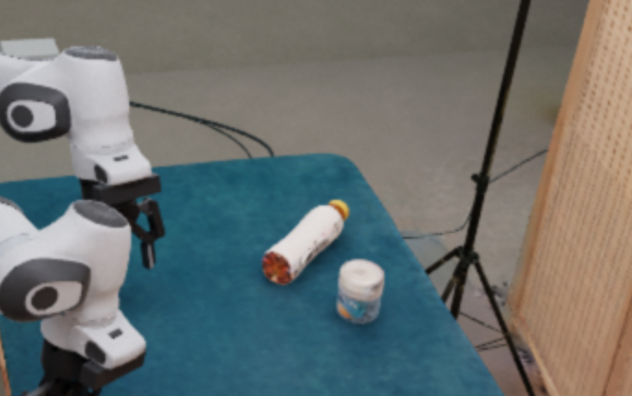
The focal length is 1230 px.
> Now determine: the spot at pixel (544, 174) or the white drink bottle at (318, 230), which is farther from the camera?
The spot at pixel (544, 174).
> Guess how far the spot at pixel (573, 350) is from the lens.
9.3 feet.
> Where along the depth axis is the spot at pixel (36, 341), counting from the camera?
6.2 feet.
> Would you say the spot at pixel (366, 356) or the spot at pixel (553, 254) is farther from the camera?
The spot at pixel (553, 254).
